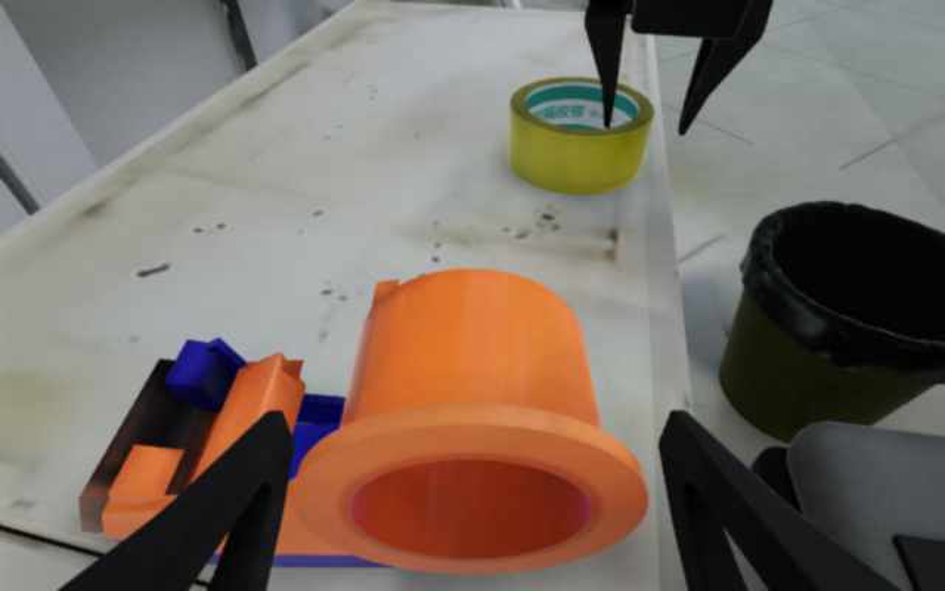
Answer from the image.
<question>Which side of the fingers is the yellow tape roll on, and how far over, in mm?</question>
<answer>Right 52 mm</answer>
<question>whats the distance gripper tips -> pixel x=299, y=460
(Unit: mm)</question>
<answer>105 mm</answer>
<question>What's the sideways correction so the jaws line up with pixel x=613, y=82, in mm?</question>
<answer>Right 83 mm</answer>
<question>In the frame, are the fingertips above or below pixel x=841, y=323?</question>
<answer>Below</answer>
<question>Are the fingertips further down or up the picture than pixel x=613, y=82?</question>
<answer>Down</answer>
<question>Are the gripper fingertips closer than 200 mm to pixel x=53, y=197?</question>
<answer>No</answer>
